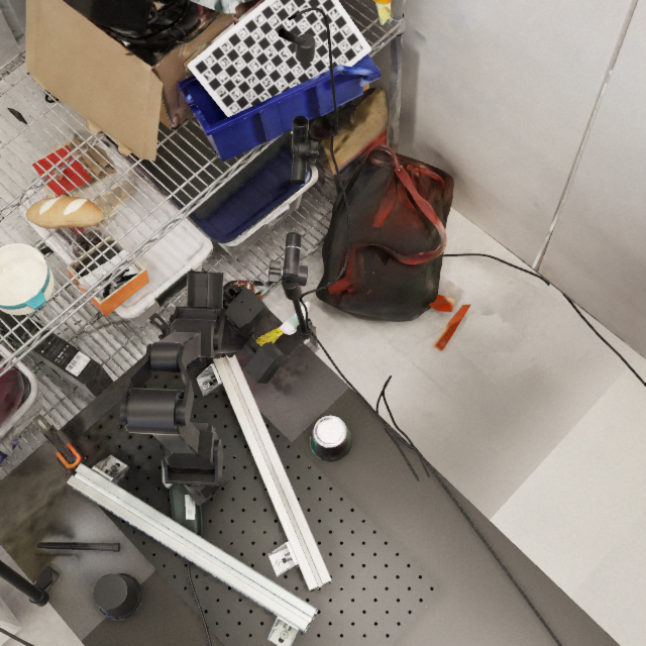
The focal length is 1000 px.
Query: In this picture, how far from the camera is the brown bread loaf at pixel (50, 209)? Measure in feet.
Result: 6.1 ft
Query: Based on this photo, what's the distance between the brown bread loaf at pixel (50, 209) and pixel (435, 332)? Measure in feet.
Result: 3.6 ft
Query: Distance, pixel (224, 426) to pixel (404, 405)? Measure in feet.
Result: 2.9 ft
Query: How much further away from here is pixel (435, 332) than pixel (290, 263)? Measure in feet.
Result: 3.4 ft
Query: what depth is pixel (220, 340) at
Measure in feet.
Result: 5.0 ft
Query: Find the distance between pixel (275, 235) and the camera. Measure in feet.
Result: 8.9 ft
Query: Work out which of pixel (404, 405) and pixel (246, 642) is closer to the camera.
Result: Pixel (246, 642)
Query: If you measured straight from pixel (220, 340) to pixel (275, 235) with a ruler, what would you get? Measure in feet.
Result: 4.0 ft
